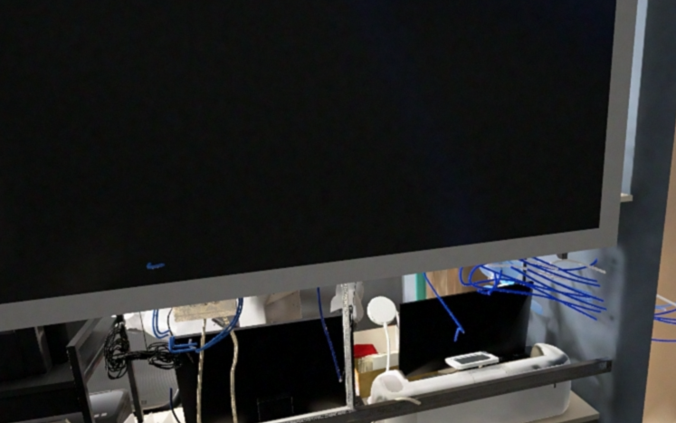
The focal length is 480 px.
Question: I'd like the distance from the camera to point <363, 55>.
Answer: I'd estimate 86.7 cm.

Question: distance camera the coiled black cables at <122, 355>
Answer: It's about 100.9 cm away.

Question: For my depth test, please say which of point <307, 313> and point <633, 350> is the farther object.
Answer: That would be point <307, 313>.

